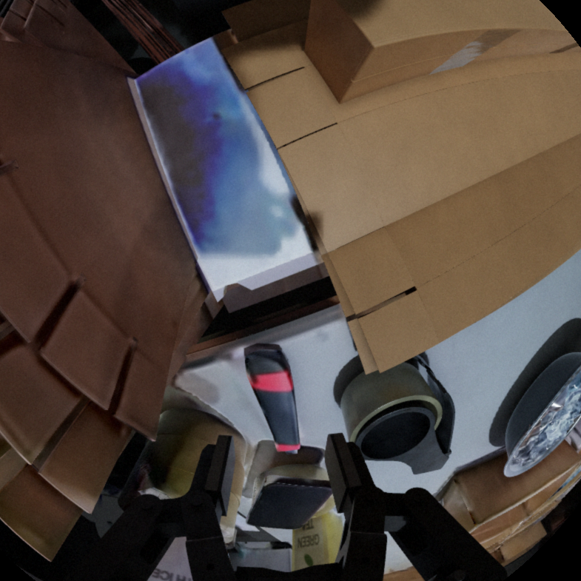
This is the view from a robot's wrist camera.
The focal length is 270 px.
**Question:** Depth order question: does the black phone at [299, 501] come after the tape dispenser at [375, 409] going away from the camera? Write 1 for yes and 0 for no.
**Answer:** 1

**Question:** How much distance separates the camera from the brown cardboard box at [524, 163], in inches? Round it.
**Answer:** Estimated at 8 in.

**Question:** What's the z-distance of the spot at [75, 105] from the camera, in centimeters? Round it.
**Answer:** About 11 cm.

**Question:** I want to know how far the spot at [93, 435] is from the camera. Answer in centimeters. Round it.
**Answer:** Around 9 cm.

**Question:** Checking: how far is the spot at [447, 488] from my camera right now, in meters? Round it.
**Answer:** 0.34 m, roughly.

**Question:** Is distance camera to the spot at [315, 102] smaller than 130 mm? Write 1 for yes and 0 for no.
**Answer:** 0

